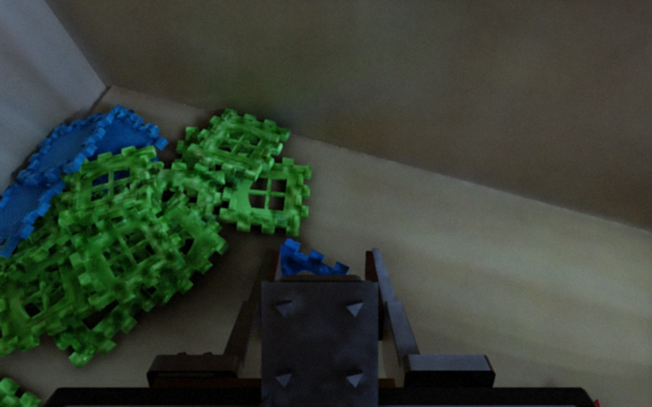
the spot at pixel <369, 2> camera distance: 0.170 m.
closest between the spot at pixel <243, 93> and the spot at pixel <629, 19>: The spot at pixel <629, 19>.
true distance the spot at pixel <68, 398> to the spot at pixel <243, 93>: 0.194 m.
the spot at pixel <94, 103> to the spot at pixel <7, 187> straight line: 0.085 m.
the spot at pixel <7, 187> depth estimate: 0.246 m.
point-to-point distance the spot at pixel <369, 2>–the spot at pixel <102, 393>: 0.170 m.
